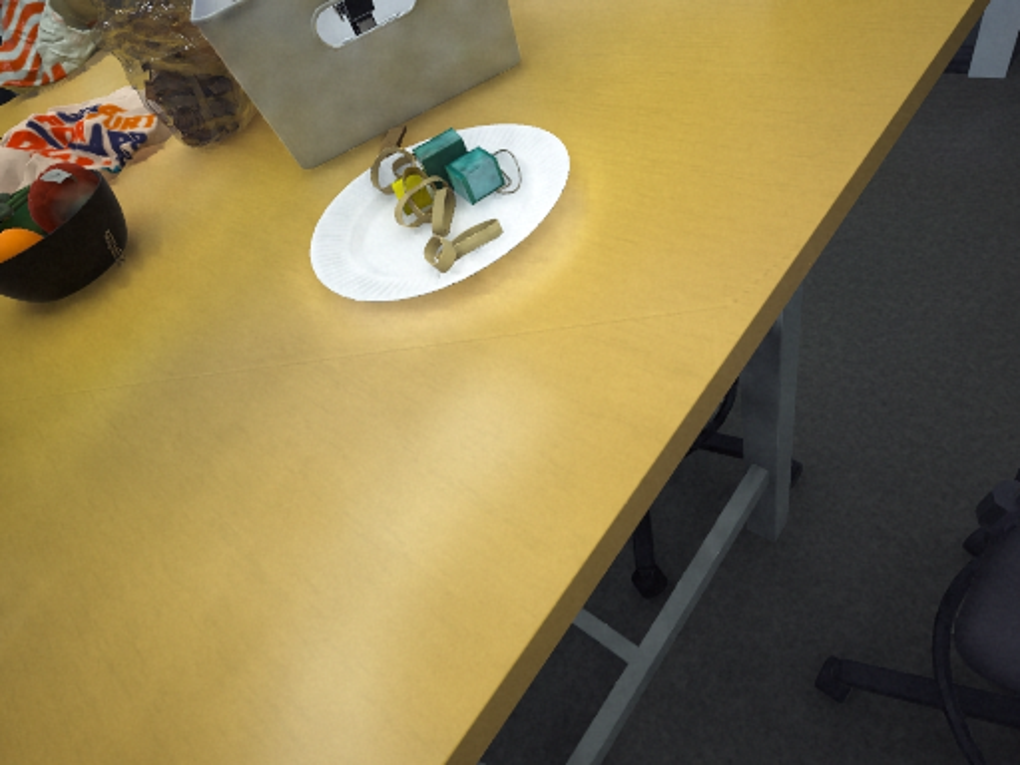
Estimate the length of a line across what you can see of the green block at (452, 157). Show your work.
Physical size ≈ 4.0 cm
Edge pixels: (426, 173), (467, 149)
Size in pixels = √((467 - 426)² + (173 - 149)²) = 48 px
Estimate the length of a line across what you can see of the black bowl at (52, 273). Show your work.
Physical size ≈ 14.0 cm
Edge pixels: (21, 300), (117, 200)
Size in pixels = √((117 - 21)² + (300 - 200)²) = 139 px
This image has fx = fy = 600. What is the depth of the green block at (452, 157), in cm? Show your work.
Distance from the camera = focal length · physical size / size in pixels = 600 · 4.0 / 48 = 50.0 cm
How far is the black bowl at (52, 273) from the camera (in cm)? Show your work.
Distance from the camera = focal length · physical size / size in pixels = 600 · 14.0 / 139 = 60.4 cm
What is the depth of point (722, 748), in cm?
104.9
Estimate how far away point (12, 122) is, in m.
1.261
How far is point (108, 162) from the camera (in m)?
0.829
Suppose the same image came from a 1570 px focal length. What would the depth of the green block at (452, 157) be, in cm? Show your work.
Distance from the camera = focal length · physical size / size in pixels = 1570 · 4.0 / 48 = 130.8 cm
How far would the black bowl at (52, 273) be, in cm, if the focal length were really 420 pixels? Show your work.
Distance from the camera = focal length · physical size / size in pixels = 420 · 14.0 / 139 = 42.3 cm
